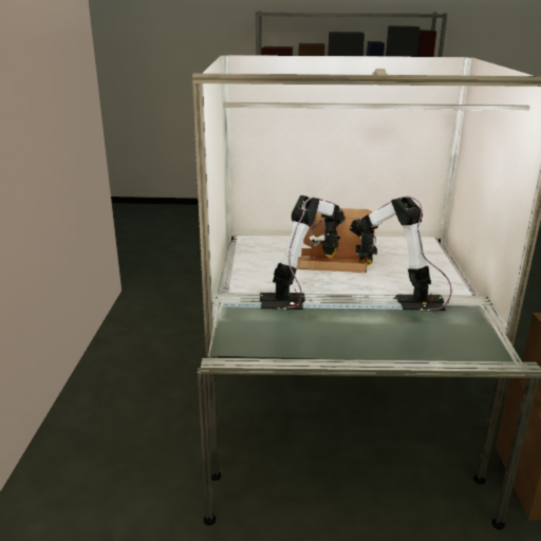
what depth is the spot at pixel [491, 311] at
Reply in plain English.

The camera sees the spot at pixel [491, 311] at a depth of 248 cm.

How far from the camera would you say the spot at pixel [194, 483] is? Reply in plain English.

The spot at pixel [194, 483] appears at a camera distance of 263 cm.

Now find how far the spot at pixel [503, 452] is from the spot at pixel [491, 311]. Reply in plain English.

The direct distance between the spot at pixel [491, 311] and the spot at pixel [503, 452] works out to 76 cm.

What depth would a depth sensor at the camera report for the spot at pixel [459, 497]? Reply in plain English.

In camera coordinates, the spot at pixel [459, 497] has a depth of 257 cm.

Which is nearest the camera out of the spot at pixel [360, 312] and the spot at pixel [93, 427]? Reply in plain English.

Of the spot at pixel [360, 312] and the spot at pixel [93, 427], the one in front from the camera's view is the spot at pixel [360, 312].

